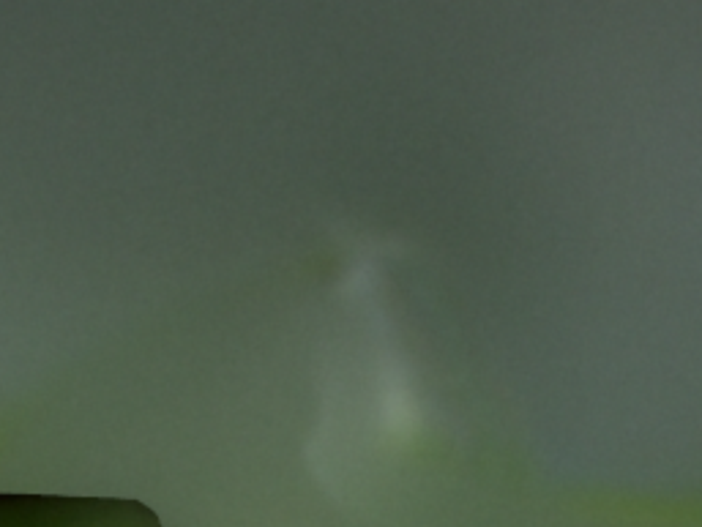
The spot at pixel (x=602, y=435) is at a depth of 92 centimetres.
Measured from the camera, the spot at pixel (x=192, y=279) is 89 centimetres away.
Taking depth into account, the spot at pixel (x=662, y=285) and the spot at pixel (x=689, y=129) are 3 centimetres apart.
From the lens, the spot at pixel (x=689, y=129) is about 91 centimetres away.
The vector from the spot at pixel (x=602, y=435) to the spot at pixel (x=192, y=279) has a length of 9 centimetres.
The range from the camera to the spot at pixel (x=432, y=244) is 90 centimetres.
